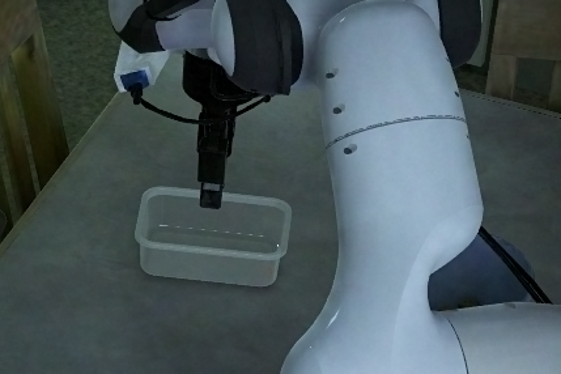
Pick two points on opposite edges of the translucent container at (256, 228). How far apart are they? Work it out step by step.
True span ≈ 15.3 cm
Edge pixels: (136, 228), (287, 244)
Apparent span = √((287 - 136)² + (244 - 228)²) = 152 px
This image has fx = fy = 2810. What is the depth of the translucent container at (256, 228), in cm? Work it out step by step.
Depth = focal length × true span / apparent span = 2810 × 15.3 / 152 = 282.8 cm
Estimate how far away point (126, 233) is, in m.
2.893
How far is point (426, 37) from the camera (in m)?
2.145
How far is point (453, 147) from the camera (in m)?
2.121
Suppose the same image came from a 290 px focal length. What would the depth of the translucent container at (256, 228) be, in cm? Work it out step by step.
Depth = focal length × true span / apparent span = 290 × 15.3 / 152 = 29.2 cm
